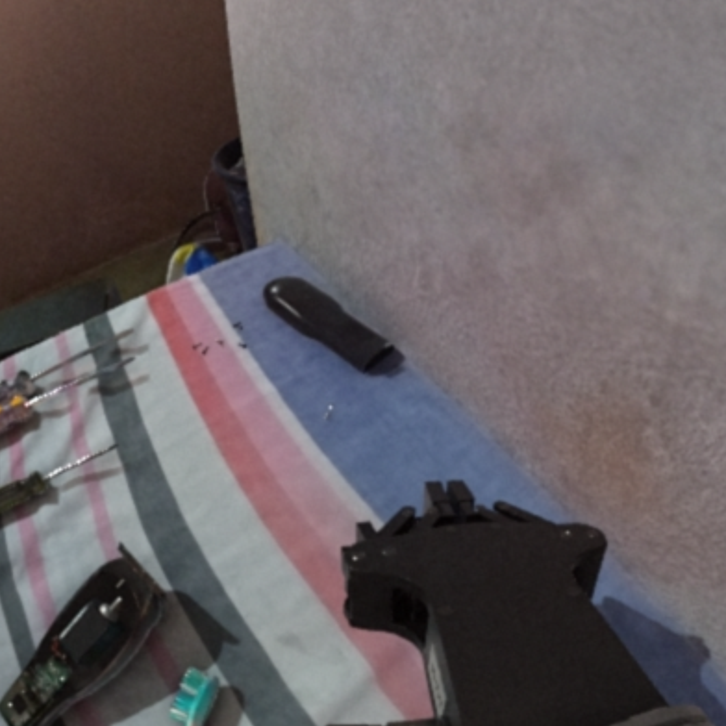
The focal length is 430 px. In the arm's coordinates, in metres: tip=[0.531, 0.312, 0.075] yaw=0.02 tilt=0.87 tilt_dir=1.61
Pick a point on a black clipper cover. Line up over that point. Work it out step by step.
Black clipper cover: at (345, 332)
Where the gripper would land: (426, 533)
Gap right in the picture ≈ -0.046 m
Gap up in the picture ≈ 0.148 m
Picture right, in the arm's axes = (cos(yaw), sin(yaw)) = (cos(0.02), sin(0.02)) = (1.000, 0.020)
Picture up, in the arm's axes = (-sin(yaw), cos(yaw)) = (-0.020, 1.000)
Move = gap right · picture right + gap up · picture up = -0.046 · (1.000, 0.020) + 0.148 · (-0.020, 1.000) = (-0.049, 0.147) m
New position = tip + move = (0.531, 0.312) + (-0.049, 0.147) = (0.482, 0.459) m
Distance to move = √((-0.049)² + 0.147²) = 0.155 m
Already lined up (within 0.02 m)? 0.155 ≥ 0.02, so no
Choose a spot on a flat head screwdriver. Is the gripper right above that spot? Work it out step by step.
Flat head screwdriver: at (21, 382)
Where the gripper would land: (426, 533)
Gap right in the picture ≈ -0.307 m
Gap up in the picture ≈ 0.090 m
Picture right, in the arm's axes = (cos(yaw), sin(yaw)) = (cos(0.02), sin(0.02)) = (1.000, 0.020)
Picture up, in the arm's axes = (-sin(yaw), cos(yaw)) = (-0.020, 1.000)
Move = gap right · picture right + gap up · picture up = -0.307 · (1.000, 0.020) + 0.090 · (-0.020, 1.000) = (-0.309, 0.084) m
New position = tip + move = (0.531, 0.312) + (-0.309, 0.084) = (0.222, 0.396) m
Distance to move = √((-0.309)² + 0.084²) = 0.320 m
Lined up (within 0.02 m)? 0.320 ≥ 0.02, so no
